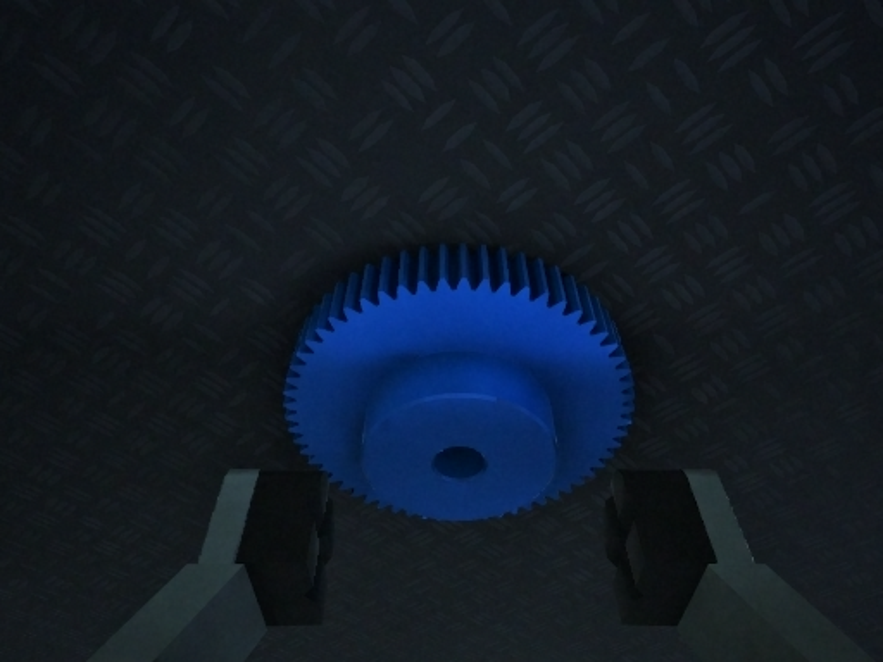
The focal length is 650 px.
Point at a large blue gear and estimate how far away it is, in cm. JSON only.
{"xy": [488, 355], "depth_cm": 10.7}
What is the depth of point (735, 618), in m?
0.083
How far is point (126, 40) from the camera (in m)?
0.086
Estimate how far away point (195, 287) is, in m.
0.112
